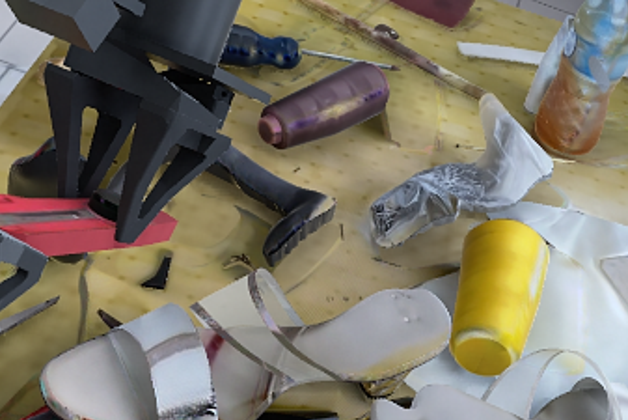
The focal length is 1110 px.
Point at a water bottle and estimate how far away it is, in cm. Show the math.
Location: (614, 28)
Edge pixels: (561, 59), (618, 82)
Span in the image = sqrt((618 - 561)**2 + (82 - 59)**2) = 61 px
True span ~ 5.6 cm
Distance = focal length * true span / span in the image = 1110 * 5.6 / 61 = 101.9 cm
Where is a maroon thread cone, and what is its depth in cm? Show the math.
Location: (349, 84)
Edge pixels: (311, 84), (336, 134)
Span in the image = sqrt((336 - 311)**2 + (134 - 84)**2) = 56 px
True span ~ 4.7 cm
Distance = focal length * true span / span in the image = 1110 * 4.7 / 56 = 93.2 cm
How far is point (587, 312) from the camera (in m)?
0.92
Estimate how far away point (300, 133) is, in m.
0.94
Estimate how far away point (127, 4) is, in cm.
52.5
